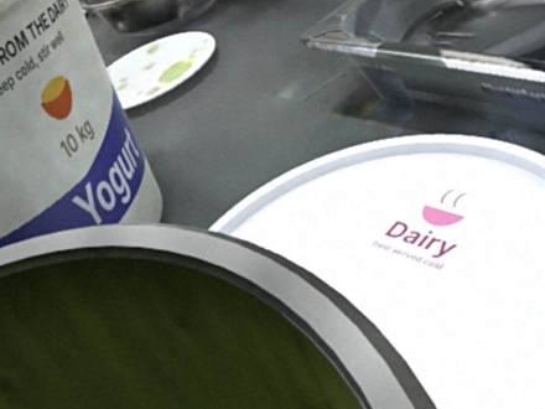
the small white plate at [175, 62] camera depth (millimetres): 729
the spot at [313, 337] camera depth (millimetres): 108
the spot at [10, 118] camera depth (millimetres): 348
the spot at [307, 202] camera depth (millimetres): 419
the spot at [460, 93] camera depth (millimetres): 437
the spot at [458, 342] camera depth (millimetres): 293
